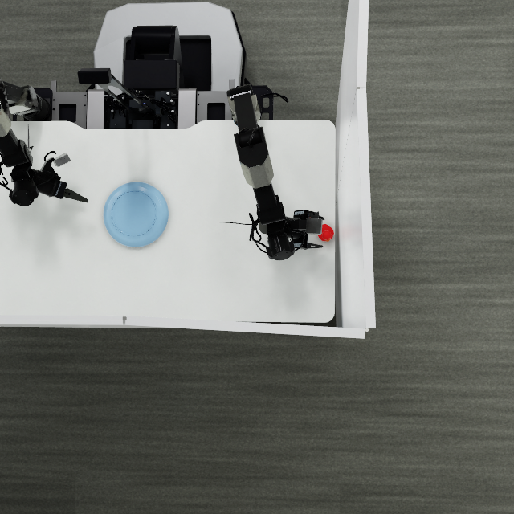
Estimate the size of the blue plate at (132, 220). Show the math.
Real size ≈ 19.2 cm
Edge pixels: (106, 229), (165, 199)
Size in pixels = √((165 − 106)² + (229 − 199)²) = 66 px
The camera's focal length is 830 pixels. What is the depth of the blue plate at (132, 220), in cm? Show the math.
Distance from the camera = focal length × real size / size in pixels = 830 × 19.2 / 66 = 241.5 cm
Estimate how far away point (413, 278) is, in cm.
313.8
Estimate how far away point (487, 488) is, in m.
3.05
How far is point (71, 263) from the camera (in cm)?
246.2
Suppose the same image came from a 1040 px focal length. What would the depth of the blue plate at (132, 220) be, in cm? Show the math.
Distance from the camera = focal length × real size / size in pixels = 1040 × 19.2 / 66 = 302.5 cm
